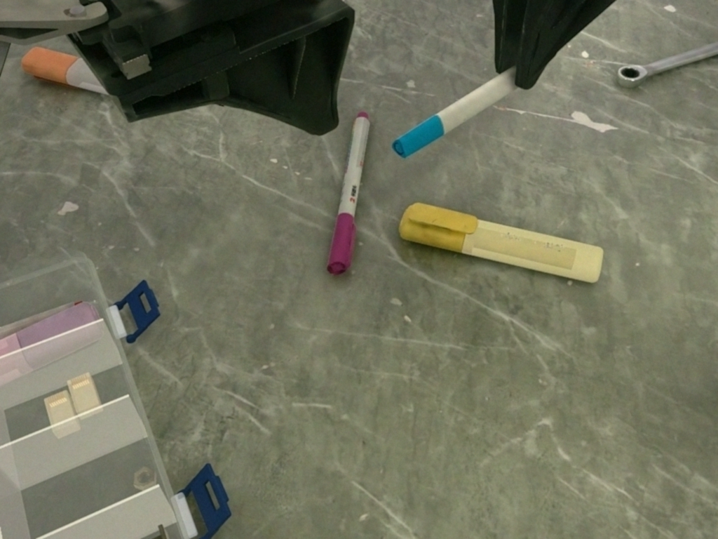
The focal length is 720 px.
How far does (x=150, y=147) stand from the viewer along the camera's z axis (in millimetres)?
503

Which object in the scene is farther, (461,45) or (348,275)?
(461,45)

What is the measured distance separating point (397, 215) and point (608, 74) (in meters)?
0.221

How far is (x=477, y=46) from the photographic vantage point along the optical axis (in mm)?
577

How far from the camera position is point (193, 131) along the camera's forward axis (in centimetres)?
51.3

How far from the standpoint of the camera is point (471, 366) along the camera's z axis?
1.271ft

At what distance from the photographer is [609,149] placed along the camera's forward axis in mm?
497

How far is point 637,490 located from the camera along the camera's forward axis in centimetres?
34.3

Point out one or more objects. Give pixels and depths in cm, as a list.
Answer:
- silver wrench (631, 73): 54.3 cm
- purple marker cap (347, 224): 43.9 cm
- yellow highlighter pen (565, 259): 41.6 cm
- yellow highlighter cap (453, 231): 43.0 cm
- blue marker cap (430, 125): 41.3 cm

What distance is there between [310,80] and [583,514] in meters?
0.235

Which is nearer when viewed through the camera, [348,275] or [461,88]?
[348,275]

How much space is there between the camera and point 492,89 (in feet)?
1.418

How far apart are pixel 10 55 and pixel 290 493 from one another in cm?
43.6

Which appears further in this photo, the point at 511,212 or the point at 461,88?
the point at 461,88

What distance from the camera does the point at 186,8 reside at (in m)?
0.248

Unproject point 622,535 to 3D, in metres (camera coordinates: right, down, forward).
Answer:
(0.120, 0.121, 0.330)

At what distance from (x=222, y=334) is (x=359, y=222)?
114mm

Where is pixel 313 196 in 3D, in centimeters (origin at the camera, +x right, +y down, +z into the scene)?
(-2.9, -4.7, 47.0)
